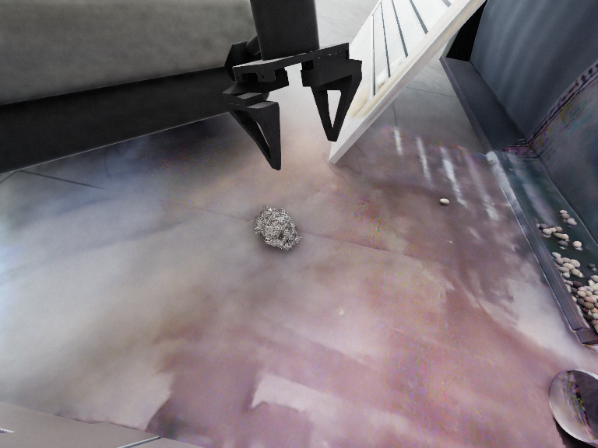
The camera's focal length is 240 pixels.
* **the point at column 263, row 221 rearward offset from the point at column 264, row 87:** 3.5 in
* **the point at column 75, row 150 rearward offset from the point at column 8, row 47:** 3.2 in
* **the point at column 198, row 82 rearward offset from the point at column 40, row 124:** 3.3 in
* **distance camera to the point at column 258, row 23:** 8.2 in
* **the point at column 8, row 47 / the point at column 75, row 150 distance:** 4.4 in
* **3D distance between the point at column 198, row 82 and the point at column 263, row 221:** 9.1 in
